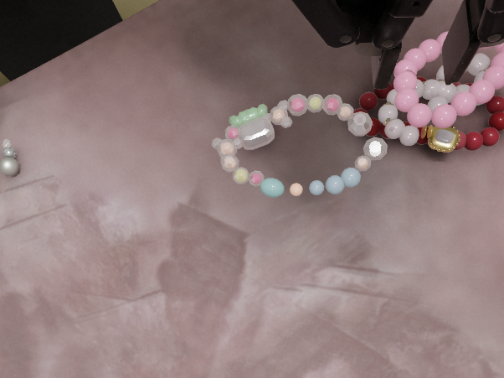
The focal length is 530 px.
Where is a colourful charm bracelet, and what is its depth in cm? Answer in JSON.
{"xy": [248, 128], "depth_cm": 30.0}
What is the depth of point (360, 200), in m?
0.294
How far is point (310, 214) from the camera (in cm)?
29.6
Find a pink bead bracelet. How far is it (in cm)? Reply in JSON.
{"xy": [462, 101], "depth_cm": 26.8}
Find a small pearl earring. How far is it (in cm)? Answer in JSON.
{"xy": [9, 161], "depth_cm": 31.6}
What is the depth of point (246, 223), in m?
0.300
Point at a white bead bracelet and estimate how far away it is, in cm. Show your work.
Location: (393, 132)
Edges: (386, 104), (409, 145)
Apparent size = √((409 - 386)² + (145 - 104)²) = 47 px
Real size ≈ 2.6 cm
Depth = focal length · real size / apparent size = 530 · 2.6 / 47 = 29.3 cm
